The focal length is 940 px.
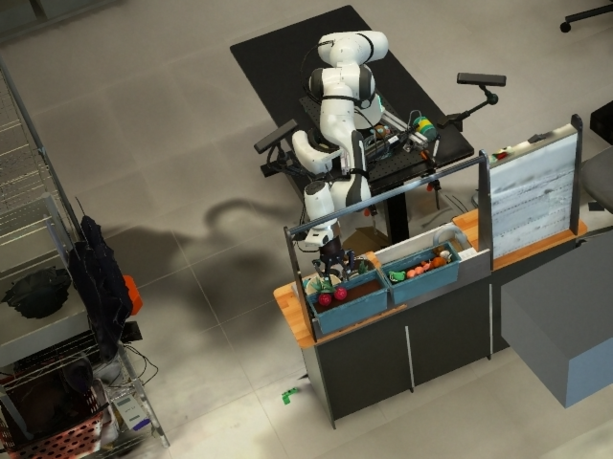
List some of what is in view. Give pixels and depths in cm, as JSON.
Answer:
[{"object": "teal box", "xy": [373, 287], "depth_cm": 314.7}, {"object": "gray faucet", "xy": [443, 229], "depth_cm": 317.3}, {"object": "green yellow can", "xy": [425, 129], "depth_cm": 355.5}]

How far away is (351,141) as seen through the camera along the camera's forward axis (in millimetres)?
3002

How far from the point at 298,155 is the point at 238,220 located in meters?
0.998

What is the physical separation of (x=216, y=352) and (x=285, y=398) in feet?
1.301

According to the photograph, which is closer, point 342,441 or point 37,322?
point 37,322

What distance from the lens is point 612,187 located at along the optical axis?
356.4cm

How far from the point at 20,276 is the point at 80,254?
1.608ft

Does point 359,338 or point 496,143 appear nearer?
point 359,338

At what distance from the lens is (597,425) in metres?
3.453

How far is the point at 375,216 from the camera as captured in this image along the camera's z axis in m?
4.375

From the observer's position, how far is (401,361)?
3.484 meters

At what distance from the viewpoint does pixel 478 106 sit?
354.1 cm

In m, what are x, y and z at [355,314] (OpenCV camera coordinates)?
(0.165, 0.283, 3.134)

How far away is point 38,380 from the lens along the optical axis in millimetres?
3319

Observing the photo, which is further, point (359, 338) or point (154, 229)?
point (154, 229)

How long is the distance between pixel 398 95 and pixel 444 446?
1.402 metres

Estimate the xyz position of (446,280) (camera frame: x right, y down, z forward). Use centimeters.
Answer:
(47.8, 17.5, 319.9)

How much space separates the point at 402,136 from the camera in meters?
3.534
